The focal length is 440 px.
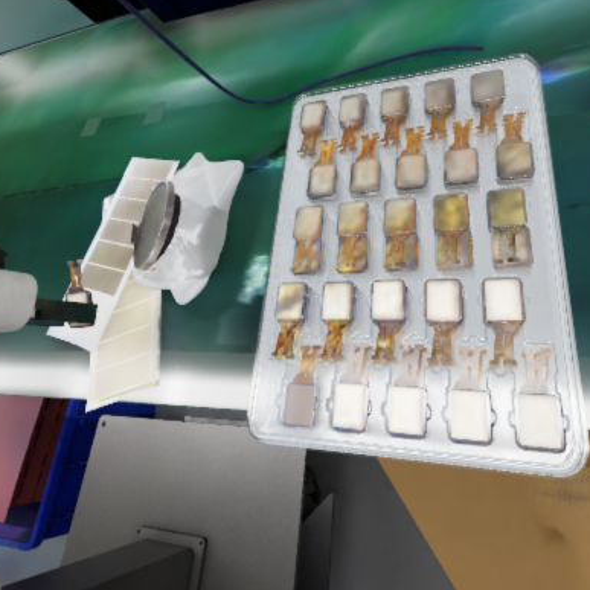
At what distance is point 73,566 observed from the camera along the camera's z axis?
38.15 inches

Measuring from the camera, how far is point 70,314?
49.2 cm

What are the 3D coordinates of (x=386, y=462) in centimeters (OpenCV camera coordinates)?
(19.0, 29.5, 93.8)

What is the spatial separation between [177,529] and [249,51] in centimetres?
96.5

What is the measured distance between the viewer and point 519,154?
37.9 cm

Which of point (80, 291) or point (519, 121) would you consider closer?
point (519, 121)

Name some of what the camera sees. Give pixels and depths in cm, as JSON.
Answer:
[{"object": "tray", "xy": [467, 133], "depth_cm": 40.9}]

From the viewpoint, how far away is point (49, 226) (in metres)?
0.801

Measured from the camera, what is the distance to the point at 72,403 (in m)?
1.322

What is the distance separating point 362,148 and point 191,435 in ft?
2.812

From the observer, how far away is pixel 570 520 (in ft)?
2.522

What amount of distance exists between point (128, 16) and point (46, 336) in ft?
2.133

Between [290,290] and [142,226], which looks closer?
[290,290]

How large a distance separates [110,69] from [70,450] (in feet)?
3.113

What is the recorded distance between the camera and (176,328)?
0.620 m

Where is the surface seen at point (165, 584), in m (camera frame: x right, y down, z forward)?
(-0.209, 0.479, 0.999)

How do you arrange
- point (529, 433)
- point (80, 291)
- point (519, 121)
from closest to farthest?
point (529, 433)
point (519, 121)
point (80, 291)

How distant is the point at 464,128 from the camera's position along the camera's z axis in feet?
1.348
